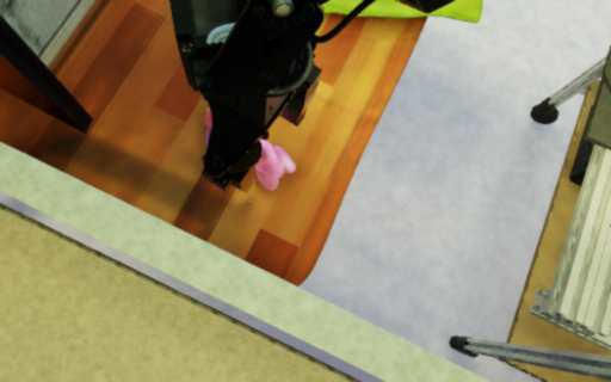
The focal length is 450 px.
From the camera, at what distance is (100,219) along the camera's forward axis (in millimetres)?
148

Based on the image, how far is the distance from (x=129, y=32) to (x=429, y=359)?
1.110 ft

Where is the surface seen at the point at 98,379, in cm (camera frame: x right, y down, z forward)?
(-7.6, 6.9, 16.7)

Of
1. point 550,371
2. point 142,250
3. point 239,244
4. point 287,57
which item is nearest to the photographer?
point 142,250

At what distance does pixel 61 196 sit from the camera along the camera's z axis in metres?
0.149

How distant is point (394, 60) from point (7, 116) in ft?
1.005

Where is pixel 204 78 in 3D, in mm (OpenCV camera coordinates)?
(-38, -42, 169)

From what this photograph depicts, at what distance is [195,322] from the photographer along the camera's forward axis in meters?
0.175

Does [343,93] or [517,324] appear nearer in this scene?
[343,93]

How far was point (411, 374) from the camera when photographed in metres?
0.144

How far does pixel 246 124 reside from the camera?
0.789ft

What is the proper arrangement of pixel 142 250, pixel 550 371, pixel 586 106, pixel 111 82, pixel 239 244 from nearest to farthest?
pixel 142 250, pixel 239 244, pixel 111 82, pixel 550 371, pixel 586 106

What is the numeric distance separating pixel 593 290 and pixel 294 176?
0.244 meters

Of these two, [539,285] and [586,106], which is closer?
[539,285]

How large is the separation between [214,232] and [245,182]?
0.287 feet

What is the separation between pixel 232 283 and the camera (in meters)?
0.146

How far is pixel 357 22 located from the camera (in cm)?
39.0

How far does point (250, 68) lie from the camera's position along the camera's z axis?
0.558 feet

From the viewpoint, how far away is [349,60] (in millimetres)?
380

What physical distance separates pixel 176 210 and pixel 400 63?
22.0 centimetres

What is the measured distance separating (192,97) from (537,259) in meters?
0.624

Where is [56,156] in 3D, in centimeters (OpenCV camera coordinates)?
(-18.4, -2.5, 33.4)
